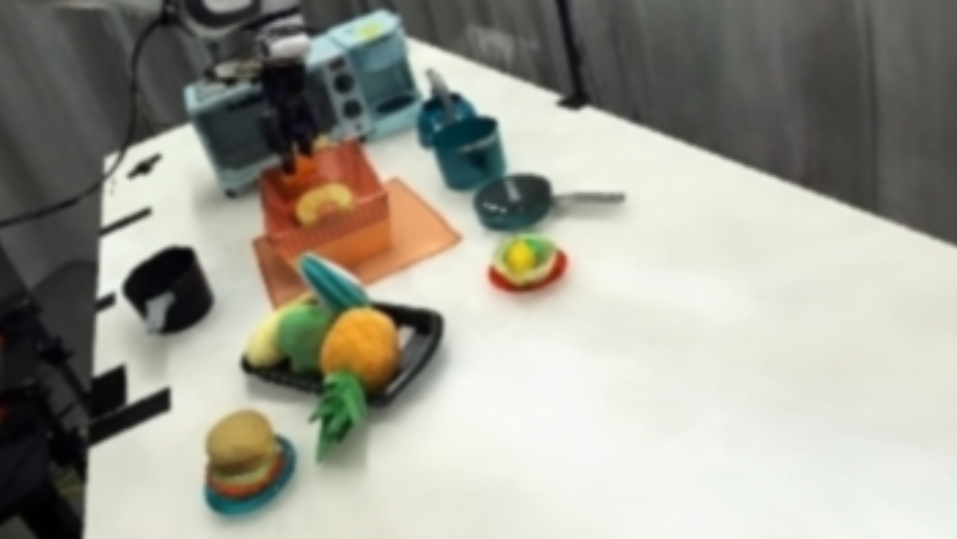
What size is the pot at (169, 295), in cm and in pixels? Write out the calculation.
True size ≈ 10.8 cm
Edge pixels: (135, 309), (205, 273)
Apparent size = √((205 - 135)² + (309 - 273)²) = 79 px
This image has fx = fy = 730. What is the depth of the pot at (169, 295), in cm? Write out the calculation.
Distance = focal length × true size / apparent size = 730 × 10.8 / 79 = 99.8 cm
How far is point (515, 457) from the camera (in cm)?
67.0
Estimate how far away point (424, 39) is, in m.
2.608
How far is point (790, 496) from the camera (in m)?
0.558
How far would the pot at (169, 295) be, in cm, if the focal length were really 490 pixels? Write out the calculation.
Distance = focal length × true size / apparent size = 490 × 10.8 / 79 = 67.0 cm
